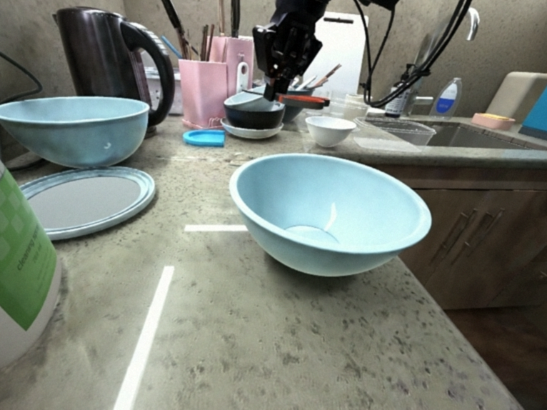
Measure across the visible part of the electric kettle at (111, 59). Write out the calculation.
True size ≈ 16.5 cm
Edge pixels: (93, 96), (131, 22)
Size in pixels = √((131 - 93)² + (96 - 22)²) = 83 px
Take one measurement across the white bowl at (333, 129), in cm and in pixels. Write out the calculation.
True size ≈ 10.2 cm
Edge pixels: (309, 131), (352, 131)
Size in pixels = 352 - 309 = 43 px
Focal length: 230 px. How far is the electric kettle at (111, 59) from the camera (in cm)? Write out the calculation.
Distance = focal length · true size / size in pixels = 230 · 16.5 / 83 = 45.7 cm
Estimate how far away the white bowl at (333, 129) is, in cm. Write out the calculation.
Distance = focal length · true size / size in pixels = 230 · 10.2 / 43 = 54.6 cm
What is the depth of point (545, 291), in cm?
107.0
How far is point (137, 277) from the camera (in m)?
0.218
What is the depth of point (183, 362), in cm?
16.0
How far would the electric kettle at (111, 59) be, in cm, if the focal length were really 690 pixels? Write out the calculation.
Distance = focal length · true size / size in pixels = 690 · 16.5 / 83 = 137.2 cm
